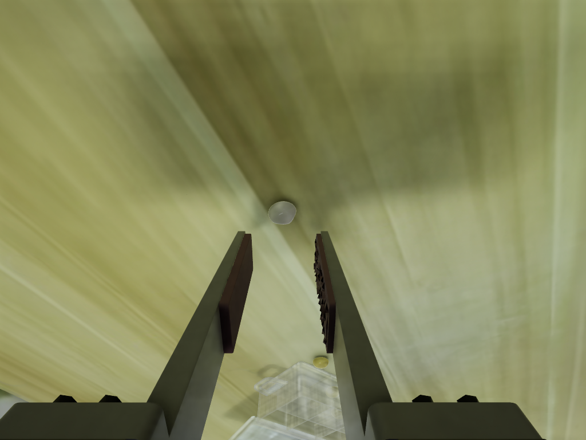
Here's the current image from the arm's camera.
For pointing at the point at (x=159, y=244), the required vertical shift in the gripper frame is down.
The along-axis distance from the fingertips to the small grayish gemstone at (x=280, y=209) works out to 1.9 cm.
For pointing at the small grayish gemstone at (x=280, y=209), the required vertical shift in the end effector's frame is up.
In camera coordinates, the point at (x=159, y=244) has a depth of 18.3 cm.
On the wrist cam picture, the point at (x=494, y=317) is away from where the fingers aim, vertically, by 8.0 cm down.
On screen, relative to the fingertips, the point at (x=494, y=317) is lower.
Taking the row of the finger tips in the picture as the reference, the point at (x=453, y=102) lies above it.
